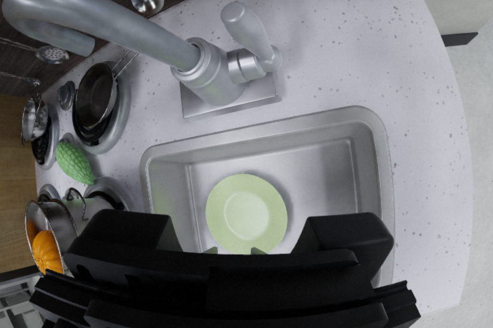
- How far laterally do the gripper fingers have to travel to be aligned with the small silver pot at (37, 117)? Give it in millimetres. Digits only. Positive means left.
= +328
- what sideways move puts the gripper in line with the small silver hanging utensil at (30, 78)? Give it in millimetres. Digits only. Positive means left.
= +354
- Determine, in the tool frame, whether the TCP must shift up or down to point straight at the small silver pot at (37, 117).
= up
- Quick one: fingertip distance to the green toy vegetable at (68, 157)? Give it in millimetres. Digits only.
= 250
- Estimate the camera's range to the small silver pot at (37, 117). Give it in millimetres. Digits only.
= 314
